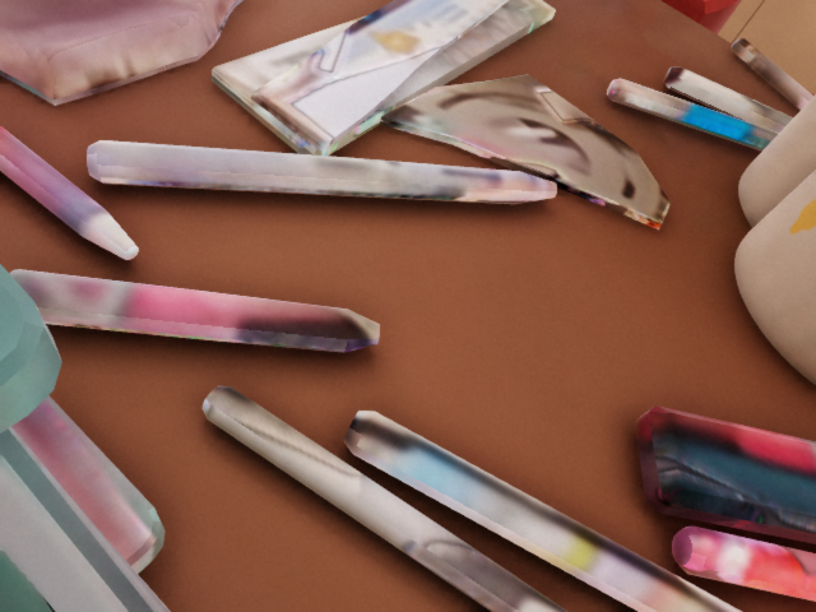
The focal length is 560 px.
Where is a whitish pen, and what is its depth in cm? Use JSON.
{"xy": [156, 168], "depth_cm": 14.6}
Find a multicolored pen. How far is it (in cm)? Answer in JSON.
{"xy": [612, 574], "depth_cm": 11.4}
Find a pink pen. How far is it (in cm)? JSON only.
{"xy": [329, 332], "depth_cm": 13.0}
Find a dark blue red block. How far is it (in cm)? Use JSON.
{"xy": [712, 473], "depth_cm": 13.0}
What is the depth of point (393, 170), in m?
0.165
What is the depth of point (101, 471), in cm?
9.4
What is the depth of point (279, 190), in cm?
15.9
